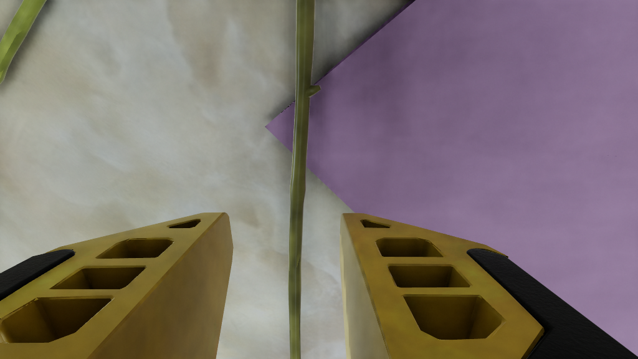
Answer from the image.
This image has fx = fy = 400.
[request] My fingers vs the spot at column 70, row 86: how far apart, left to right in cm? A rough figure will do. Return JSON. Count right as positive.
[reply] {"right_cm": -7}
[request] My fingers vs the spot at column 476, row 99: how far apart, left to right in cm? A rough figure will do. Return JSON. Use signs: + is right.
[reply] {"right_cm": 5}
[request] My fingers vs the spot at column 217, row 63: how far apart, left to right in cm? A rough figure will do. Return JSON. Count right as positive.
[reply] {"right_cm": -2}
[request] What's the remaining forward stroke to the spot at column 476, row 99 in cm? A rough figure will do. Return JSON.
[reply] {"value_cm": 3}
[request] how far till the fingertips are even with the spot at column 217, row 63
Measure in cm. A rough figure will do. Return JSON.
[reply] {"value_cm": 4}
